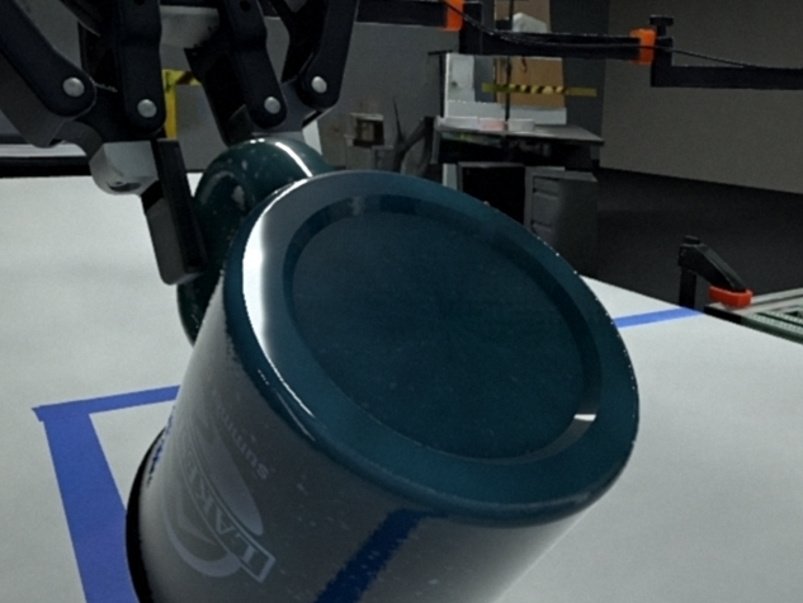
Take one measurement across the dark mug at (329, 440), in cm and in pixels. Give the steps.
True span ≈ 9.0 cm
Edge pixels: (172, 406), (601, 499)
Apparent span = sqrt((601 - 172)^2 + (499 - 406)^2) = 439 px
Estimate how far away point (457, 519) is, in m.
0.136
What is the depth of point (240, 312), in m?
0.146
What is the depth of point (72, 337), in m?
0.586
